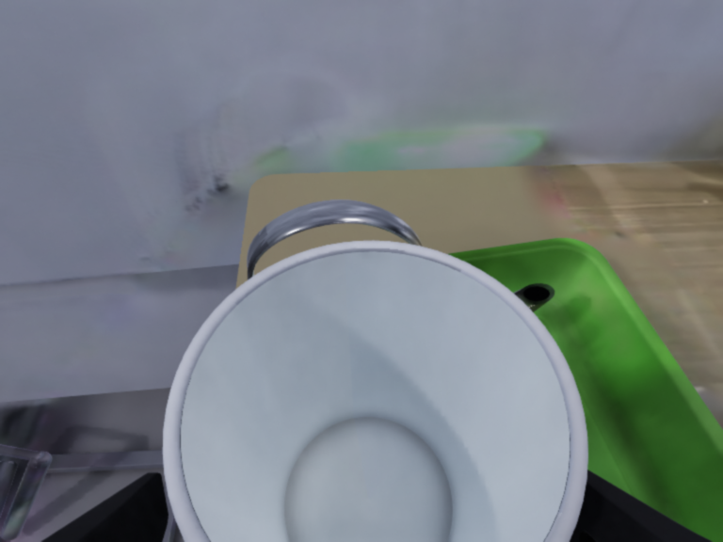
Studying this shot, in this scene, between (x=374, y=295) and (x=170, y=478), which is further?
(x=374, y=295)

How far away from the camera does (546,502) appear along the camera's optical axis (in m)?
0.077

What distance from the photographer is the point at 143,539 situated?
95 mm

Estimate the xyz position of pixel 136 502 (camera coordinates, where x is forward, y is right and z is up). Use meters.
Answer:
(0.092, -0.045, -0.046)

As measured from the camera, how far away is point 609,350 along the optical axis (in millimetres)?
314

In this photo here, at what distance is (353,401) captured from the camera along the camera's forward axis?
152 mm

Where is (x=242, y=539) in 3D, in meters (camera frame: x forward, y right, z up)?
(0.087, -0.023, -0.051)

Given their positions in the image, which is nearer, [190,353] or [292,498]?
[190,353]

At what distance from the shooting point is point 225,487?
0.093 meters

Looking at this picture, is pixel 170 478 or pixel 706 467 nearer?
pixel 170 478

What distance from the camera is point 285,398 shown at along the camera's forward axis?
12.8 centimetres

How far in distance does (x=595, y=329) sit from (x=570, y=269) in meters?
0.047

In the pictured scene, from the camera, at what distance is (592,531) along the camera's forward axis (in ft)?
0.285

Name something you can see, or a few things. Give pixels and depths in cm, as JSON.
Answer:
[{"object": "metal stand", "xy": [151, 461], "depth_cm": 93.0}, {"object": "steel kettle", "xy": [313, 219], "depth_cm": 18.8}]

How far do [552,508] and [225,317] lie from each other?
2.65 inches

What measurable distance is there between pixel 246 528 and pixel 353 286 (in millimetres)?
57

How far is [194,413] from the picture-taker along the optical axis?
0.279 ft

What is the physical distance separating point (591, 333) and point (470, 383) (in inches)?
9.90
